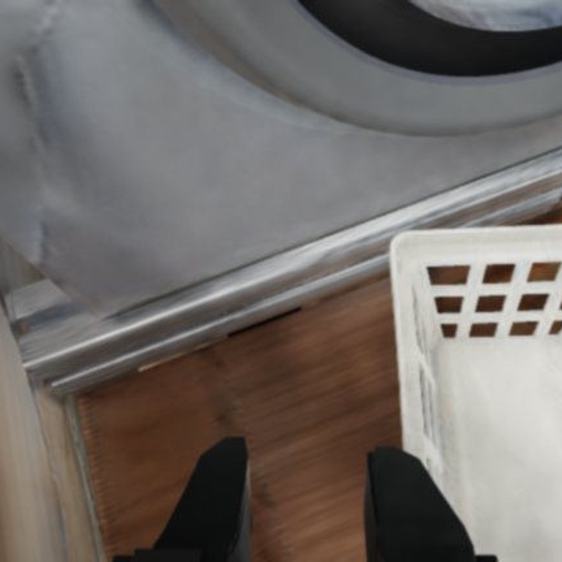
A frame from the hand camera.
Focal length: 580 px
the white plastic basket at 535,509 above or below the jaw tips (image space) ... below
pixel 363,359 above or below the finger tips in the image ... above
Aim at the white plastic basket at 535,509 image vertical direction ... down
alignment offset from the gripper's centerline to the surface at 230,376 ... left 1.3 inches; down 2.4 inches
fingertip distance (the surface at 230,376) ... 4.7 inches
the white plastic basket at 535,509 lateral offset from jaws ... right 3.5 inches
